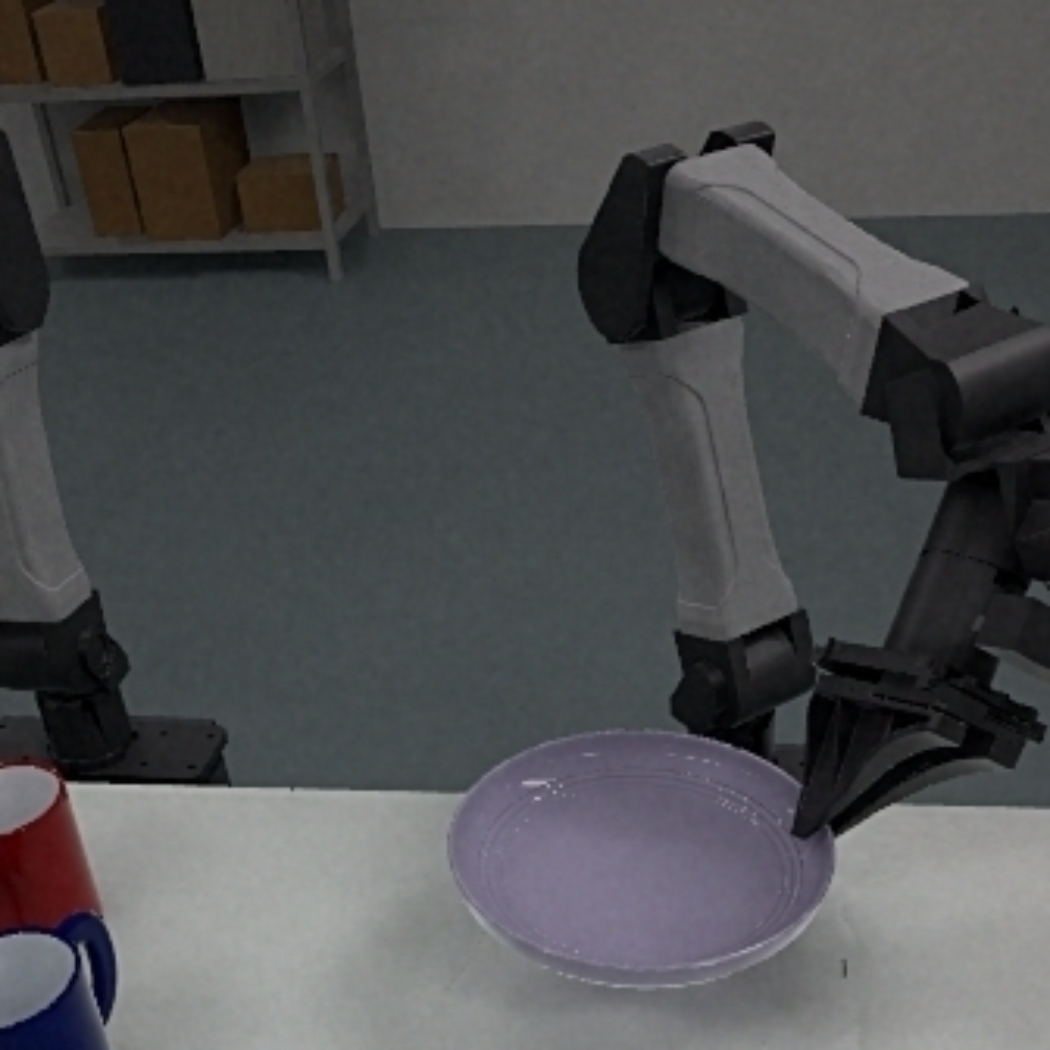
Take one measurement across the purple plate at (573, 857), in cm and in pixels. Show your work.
True size ≈ 19.9 cm
Edges: (450, 857), (834, 857)
Apparent size = 834 - 450 = 384 px
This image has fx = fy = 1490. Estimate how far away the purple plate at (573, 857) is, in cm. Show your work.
Depth = focal length · true size / apparent size = 1490 · 19.9 / 384 = 77.2 cm
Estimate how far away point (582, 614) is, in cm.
263.5
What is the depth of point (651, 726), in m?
2.342
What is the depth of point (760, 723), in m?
1.026
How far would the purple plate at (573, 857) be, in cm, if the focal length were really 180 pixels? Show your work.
Depth = focal length · true size / apparent size = 180 · 19.9 / 384 = 9.3 cm
